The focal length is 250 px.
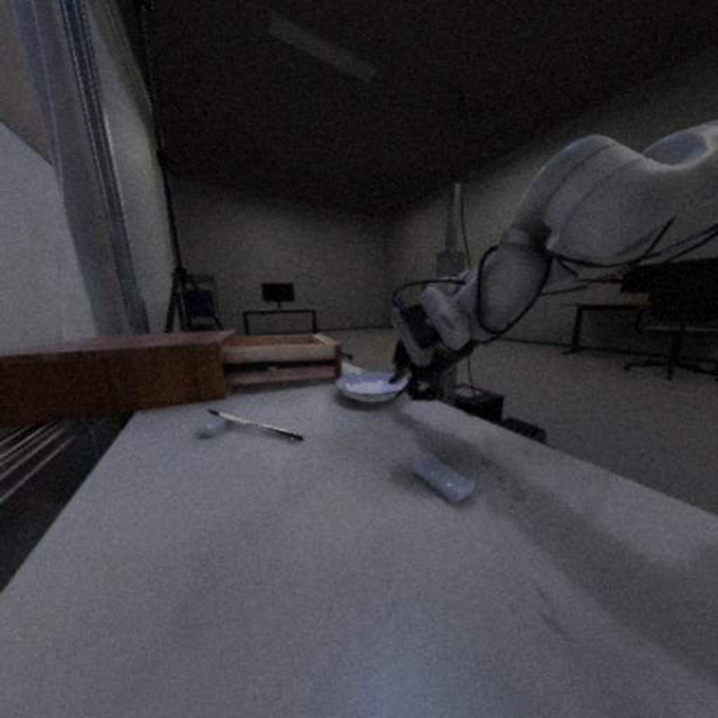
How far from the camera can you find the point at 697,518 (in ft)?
0.82

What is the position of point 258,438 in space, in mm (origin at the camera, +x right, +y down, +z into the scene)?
(-171, 135, 420)

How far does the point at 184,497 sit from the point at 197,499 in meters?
0.02

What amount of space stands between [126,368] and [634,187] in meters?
0.79

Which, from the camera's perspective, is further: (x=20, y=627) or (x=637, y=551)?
(x=637, y=551)

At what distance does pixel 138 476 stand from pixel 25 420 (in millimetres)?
384

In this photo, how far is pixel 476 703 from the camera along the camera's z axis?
13.8 centimetres

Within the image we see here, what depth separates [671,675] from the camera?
0.481 ft

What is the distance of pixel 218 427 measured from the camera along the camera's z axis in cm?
43.9

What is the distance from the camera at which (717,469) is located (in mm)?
1129

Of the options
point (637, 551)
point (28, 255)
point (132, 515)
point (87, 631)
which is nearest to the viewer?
point (87, 631)

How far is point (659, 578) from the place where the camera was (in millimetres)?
198

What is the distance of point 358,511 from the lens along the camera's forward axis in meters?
0.27

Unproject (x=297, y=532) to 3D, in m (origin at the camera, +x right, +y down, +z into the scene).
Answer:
(-0.061, 0.172, 0.244)

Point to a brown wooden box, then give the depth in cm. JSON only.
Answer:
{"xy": [37, 387], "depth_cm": 47.5}

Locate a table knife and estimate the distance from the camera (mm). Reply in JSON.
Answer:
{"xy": [247, 422], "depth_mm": 446}

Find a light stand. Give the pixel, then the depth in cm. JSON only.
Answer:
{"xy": [181, 272], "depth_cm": 107.9}

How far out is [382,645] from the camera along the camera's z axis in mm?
161

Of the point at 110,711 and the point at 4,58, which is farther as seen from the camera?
the point at 4,58

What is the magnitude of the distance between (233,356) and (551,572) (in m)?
0.65
